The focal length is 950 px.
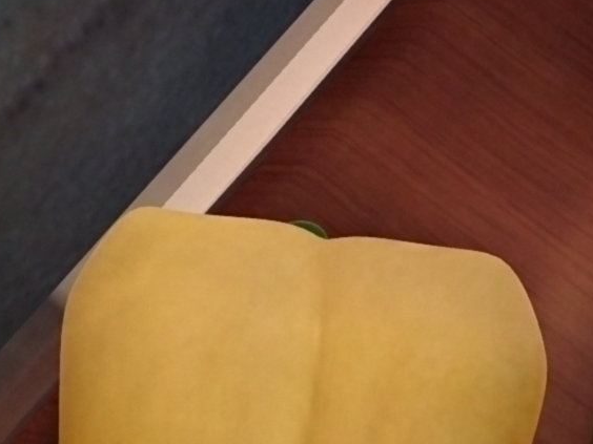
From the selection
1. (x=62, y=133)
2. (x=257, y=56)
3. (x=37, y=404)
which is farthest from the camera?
(x=257, y=56)

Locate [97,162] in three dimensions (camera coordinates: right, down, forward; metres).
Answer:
(-0.032, -0.010, 0.152)

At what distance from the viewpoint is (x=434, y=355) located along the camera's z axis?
0.072 m

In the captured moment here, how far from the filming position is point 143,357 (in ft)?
0.233

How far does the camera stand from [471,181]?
124 millimetres

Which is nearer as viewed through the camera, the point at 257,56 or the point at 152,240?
the point at 152,240

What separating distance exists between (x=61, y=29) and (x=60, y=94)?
11 mm

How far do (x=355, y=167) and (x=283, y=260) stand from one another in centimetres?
5.1

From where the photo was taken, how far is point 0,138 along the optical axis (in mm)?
129

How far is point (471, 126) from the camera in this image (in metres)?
0.126

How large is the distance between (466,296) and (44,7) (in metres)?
0.074

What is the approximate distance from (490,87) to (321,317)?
0.065 m

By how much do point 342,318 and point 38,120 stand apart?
0.247 ft

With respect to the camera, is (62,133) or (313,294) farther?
(62,133)

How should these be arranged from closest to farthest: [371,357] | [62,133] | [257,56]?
[371,357], [62,133], [257,56]

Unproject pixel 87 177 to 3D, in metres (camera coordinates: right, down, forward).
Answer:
(-0.033, -0.007, 0.152)

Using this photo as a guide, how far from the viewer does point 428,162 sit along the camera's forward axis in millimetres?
124

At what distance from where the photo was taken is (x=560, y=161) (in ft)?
0.414

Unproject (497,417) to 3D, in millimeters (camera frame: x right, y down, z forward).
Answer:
(16, 15, 74)

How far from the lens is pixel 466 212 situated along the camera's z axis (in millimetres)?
123

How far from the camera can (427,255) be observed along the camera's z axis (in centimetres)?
7.7

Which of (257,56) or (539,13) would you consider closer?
(539,13)

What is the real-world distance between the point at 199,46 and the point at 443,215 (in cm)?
5.9
